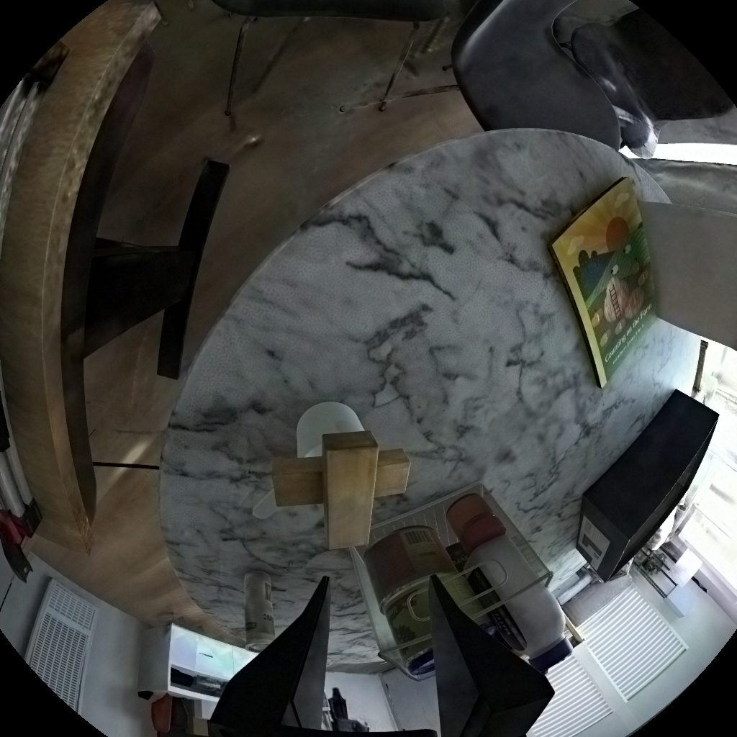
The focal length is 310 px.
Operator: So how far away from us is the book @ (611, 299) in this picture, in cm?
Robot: 23.8 centimetres.
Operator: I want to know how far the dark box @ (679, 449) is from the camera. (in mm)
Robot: 318 millimetres.
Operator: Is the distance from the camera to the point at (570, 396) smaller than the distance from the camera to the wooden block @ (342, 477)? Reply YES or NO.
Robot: NO.
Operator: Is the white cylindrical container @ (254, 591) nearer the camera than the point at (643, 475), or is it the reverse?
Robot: The white cylindrical container @ (254, 591).
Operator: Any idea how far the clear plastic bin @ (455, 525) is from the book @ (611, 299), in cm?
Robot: 26.5 centimetres.
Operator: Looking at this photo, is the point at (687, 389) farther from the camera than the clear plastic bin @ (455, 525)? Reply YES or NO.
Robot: YES.
